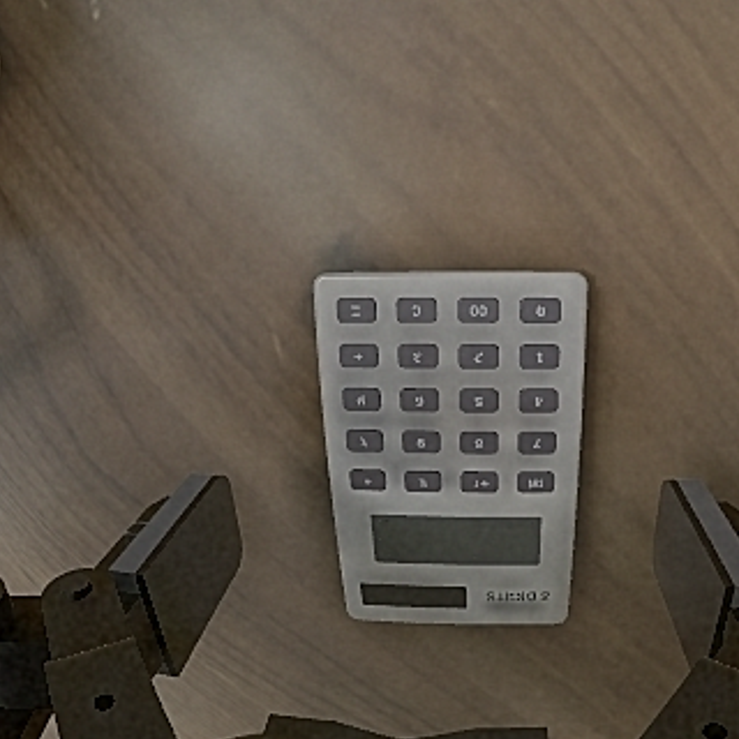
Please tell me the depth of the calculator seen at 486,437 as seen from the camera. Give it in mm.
128
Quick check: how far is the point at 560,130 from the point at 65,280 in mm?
121
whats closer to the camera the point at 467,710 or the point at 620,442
point at 620,442
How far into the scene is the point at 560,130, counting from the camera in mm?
115
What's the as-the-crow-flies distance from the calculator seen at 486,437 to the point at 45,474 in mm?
126
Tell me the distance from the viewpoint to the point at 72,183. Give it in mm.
137
